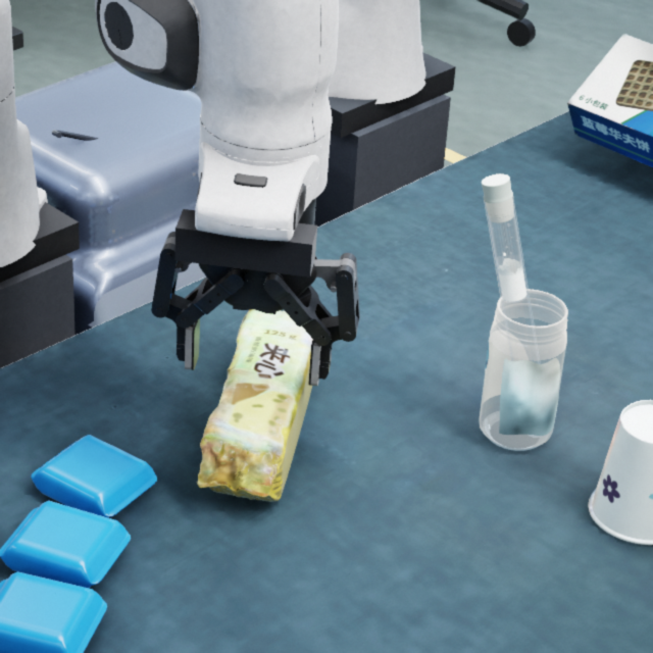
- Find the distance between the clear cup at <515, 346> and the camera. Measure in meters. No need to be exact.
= 1.3
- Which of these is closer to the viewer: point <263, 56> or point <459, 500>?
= point <263, 56>
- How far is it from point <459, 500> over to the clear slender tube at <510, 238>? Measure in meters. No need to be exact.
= 0.2
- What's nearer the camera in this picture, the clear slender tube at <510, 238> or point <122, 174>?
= clear slender tube at <510, 238>
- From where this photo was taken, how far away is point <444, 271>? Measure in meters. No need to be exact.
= 1.5
